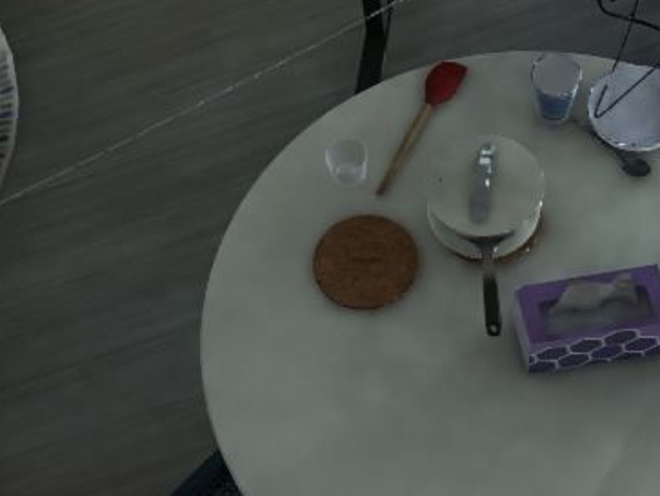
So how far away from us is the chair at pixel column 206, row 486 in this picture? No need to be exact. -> The chair at pixel column 206, row 486 sits about 2.4 metres away.
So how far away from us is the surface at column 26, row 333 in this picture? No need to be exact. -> The surface at column 26, row 333 sits about 3.1 metres away.
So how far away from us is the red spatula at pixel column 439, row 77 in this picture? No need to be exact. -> The red spatula at pixel column 439, row 77 sits about 2.4 metres away.
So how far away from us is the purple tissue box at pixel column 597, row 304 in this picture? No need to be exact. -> The purple tissue box at pixel column 597, row 304 sits about 2.0 metres away.
